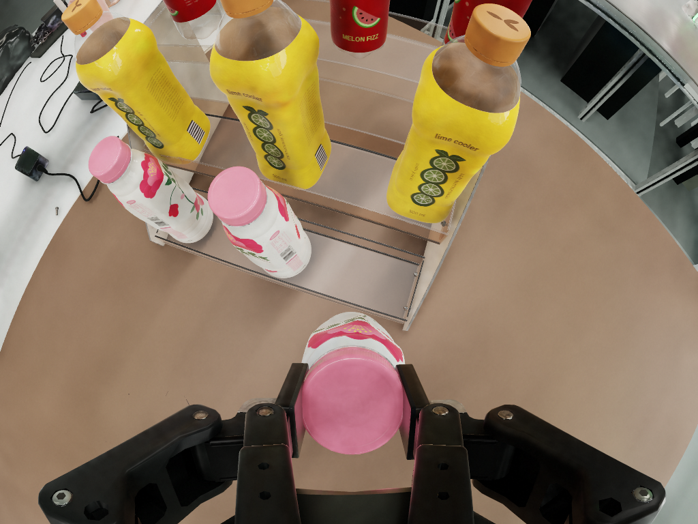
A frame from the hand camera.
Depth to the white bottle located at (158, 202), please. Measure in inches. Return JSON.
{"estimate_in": 11.5}
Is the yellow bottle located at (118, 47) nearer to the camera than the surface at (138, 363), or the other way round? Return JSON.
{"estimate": "yellow bottle located at (118, 47)"}
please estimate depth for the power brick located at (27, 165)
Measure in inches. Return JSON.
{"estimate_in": 16.7}
